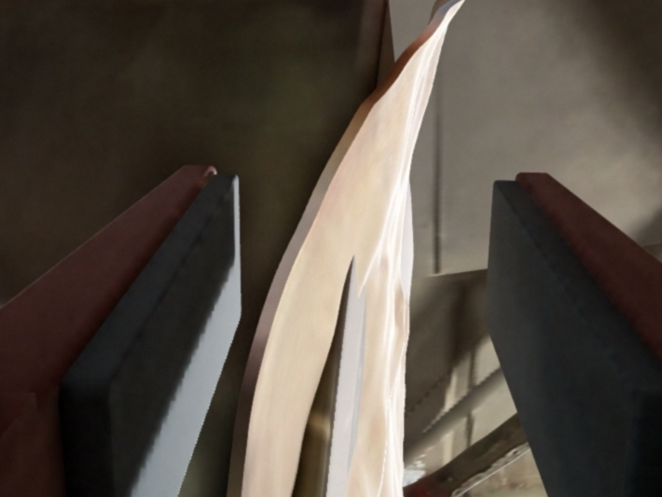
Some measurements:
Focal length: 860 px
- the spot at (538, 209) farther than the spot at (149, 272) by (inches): 0.8
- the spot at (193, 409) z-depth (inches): 3.2
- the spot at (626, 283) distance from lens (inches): 2.7
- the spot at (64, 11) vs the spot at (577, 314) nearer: spot at (577, 314)
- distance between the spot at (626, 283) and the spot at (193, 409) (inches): 1.6
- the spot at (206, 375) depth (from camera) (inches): 3.5
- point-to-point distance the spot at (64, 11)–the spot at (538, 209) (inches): 4.5
